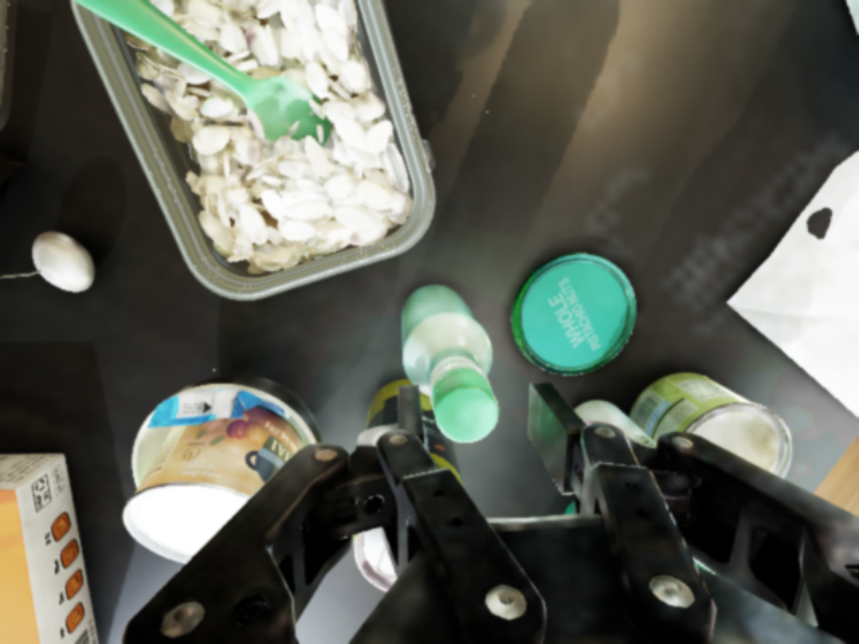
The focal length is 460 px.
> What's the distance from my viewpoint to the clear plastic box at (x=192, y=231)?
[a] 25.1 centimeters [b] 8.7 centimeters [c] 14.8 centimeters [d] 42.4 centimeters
a
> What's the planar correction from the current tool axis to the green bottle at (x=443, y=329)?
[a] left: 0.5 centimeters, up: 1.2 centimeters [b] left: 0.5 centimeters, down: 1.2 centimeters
a
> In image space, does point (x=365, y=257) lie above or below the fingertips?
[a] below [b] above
b
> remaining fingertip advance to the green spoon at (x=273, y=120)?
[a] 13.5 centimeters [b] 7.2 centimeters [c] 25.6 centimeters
a
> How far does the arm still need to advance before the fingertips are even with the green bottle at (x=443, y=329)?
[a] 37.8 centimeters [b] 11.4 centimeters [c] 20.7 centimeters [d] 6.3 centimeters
d
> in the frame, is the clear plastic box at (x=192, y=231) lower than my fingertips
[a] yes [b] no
b
